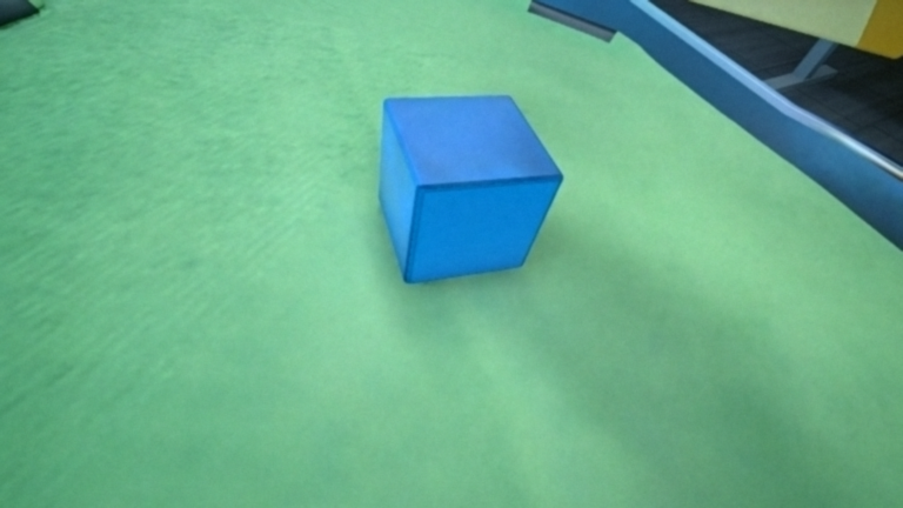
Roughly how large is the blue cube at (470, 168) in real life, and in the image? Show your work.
Actual span ≈ 3.9 cm
Edge pixels: (468, 96), (473, 273)
Apparent span = √((473 - 468)² + (273 - 96)²) = 177 px
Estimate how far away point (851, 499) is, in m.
0.08
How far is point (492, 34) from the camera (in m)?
0.19
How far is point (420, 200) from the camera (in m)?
0.08
